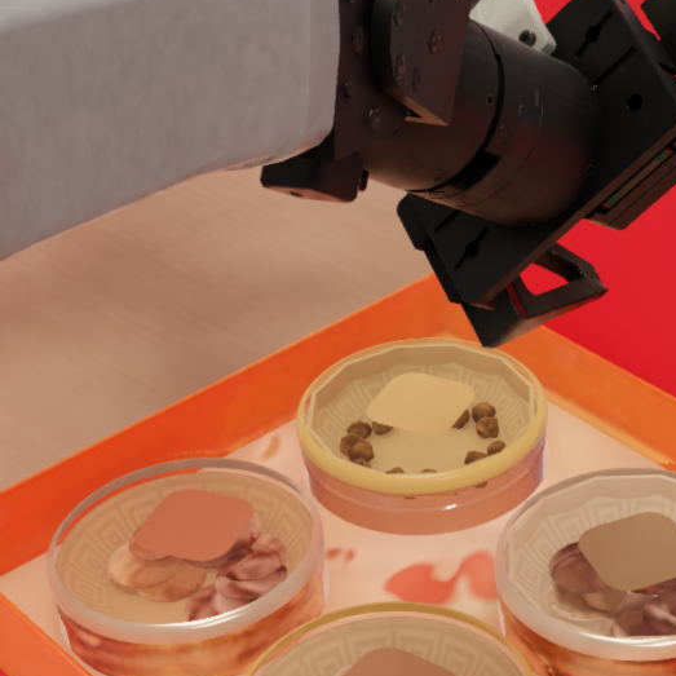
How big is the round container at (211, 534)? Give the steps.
Physical size ≈ 11.1 cm
Edges: (49, 584), (322, 530)
Apparent size = √((322 - 49)² + (584 - 530)²) = 278 px
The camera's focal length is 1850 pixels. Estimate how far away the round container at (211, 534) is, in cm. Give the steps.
Distance from the camera = focal length × physical size / apparent size = 1850 × 11.1 / 278 = 73.9 cm
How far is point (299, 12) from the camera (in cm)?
42.0
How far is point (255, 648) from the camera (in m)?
0.734
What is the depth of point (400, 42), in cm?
46.1
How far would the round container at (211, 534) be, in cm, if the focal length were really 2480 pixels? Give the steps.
Distance from the camera = focal length × physical size / apparent size = 2480 × 11.1 / 278 = 99.0 cm
